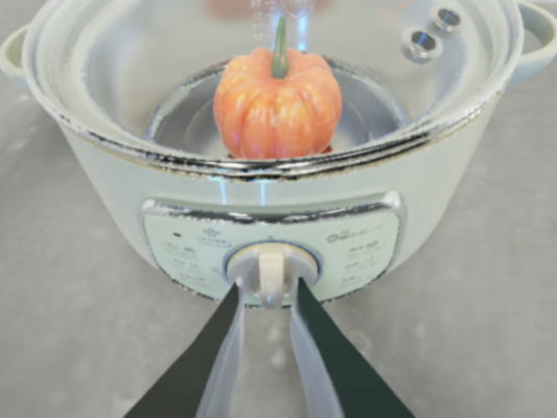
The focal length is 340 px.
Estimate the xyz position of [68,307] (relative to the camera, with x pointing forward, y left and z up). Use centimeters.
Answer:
(22.6, 14.1, -6.6)

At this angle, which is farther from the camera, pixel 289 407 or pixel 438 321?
pixel 438 321

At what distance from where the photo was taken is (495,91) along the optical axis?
12.6cm

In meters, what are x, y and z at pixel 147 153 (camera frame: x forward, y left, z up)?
(0.110, 0.043, 0.018)

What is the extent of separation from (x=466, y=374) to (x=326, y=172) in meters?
0.164

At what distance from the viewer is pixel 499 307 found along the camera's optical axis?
222 millimetres

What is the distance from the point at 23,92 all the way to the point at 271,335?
0.382 meters

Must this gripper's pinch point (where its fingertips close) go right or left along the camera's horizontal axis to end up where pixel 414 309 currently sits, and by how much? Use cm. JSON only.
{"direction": "right", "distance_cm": 9.0}

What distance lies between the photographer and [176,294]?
0.230 meters

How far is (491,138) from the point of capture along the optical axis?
1.017 ft

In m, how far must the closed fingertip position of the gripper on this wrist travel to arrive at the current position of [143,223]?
0.058

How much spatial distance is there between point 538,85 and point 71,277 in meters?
0.455

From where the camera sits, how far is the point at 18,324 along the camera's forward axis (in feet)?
0.722

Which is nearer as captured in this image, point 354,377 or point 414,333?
point 354,377

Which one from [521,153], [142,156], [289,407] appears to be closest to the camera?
[142,156]

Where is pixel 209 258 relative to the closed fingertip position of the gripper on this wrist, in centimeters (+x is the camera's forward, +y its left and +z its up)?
(0.9, 2.5, 0.8)

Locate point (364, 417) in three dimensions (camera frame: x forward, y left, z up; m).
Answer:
(0.077, -0.019, -0.046)

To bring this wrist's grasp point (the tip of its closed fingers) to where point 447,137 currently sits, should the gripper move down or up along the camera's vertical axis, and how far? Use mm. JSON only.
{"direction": "up", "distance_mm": 55}

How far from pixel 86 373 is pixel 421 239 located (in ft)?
0.694

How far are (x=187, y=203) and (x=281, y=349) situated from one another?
125mm

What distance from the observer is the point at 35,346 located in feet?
0.695

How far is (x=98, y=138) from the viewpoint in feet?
0.378

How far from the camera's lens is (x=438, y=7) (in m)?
0.137

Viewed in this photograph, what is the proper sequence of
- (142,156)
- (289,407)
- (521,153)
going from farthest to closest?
(521,153), (289,407), (142,156)

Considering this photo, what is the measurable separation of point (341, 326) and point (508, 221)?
0.151 metres

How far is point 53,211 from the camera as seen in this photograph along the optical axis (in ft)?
0.898
